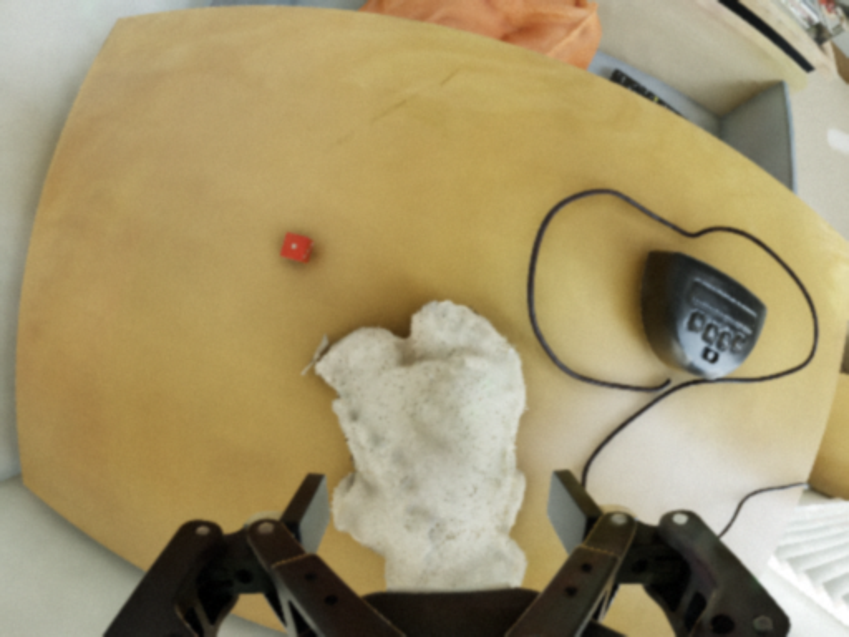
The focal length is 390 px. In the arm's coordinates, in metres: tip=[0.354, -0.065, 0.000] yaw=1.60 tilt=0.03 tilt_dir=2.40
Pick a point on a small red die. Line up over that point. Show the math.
Small red die: at (304, 247)
Going straight down, the gripper lands at: (431, 426)
Error right in the image ≈ -0.072 m
Error up in the image ≈ 0.105 m
Image right, in the arm's axes = (cos(yaw), sin(yaw)) = (cos(1.60), sin(1.60)) = (-0.029, 1.000)
Image up, in the arm's axes = (-sin(yaw), cos(yaw)) = (-1.000, -0.029)
Move = error right · image right + error up · image up = -0.072 · (-0.029, 1.000) + 0.105 · (-1.000, -0.029) = (-0.103, -0.075) m
New position = tip + move = (0.354, -0.065) + (-0.103, -0.075) = (0.251, -0.140) m
Distance to move = √((-0.103)² + (-0.075)²) = 0.127 m
Lined up to begin with (within 0.02 m)? 0.127 ≥ 0.02, so no
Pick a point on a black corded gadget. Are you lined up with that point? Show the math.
Black corded gadget: at (695, 299)
Going straight down, the gripper lands at: (431, 426)
Error right in the image ≈ 0.155 m
Error up in the image ≈ 0.077 m
Image right, in the arm's axes = (cos(yaw), sin(yaw)) = (cos(1.60), sin(1.60)) = (-0.029, 1.000)
Image up, in the arm's axes = (-sin(yaw), cos(yaw)) = (-1.000, -0.029)
Move = error right · image right + error up · image up = 0.155 · (-0.029, 1.000) + 0.077 · (-1.000, -0.029) = (-0.081, 0.153) m
New position = tip + move = (0.354, -0.065) + (-0.081, 0.153) = (0.273, 0.088) m
Distance to move = √((-0.081)² + 0.153²) = 0.173 m
Lined up (within 0.02 m)? 0.173 ≥ 0.02, so no
